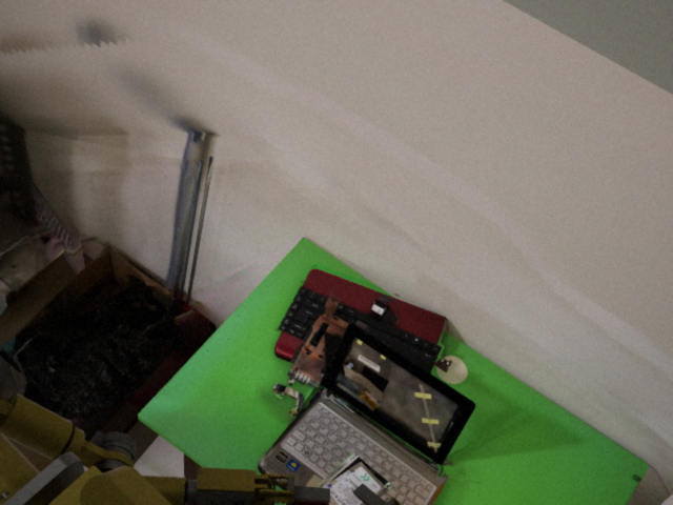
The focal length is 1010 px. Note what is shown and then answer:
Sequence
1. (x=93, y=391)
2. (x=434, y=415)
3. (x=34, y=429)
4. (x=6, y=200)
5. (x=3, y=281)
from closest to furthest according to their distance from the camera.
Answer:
(x=34, y=429), (x=434, y=415), (x=93, y=391), (x=3, y=281), (x=6, y=200)

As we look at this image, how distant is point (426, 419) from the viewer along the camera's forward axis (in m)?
1.798

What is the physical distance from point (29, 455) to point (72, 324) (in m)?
0.357

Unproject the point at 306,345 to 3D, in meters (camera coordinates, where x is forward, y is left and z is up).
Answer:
(1.920, 0.057, -0.178)

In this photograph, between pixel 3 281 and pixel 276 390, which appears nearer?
pixel 276 390

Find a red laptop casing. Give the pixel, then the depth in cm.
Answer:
(362, 301), 198.5 cm

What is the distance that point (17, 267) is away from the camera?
8.943ft

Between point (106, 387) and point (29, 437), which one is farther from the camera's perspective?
point (106, 387)

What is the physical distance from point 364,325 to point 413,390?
0.214 meters

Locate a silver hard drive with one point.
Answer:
(340, 489)

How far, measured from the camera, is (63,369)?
237.2 centimetres

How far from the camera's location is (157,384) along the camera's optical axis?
2669 mm

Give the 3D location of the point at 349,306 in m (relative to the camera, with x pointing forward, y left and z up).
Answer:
(1.977, -0.026, -0.106)

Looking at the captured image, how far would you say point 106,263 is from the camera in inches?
102.99

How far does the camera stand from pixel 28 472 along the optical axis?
1.123m

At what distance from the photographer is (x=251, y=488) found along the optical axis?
5.258ft

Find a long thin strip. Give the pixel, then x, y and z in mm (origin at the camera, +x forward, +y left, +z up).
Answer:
(198, 187), at (2113, 291, 136)

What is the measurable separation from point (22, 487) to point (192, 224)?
4.029 ft

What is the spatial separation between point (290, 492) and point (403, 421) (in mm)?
305

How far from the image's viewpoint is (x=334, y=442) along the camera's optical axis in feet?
5.987
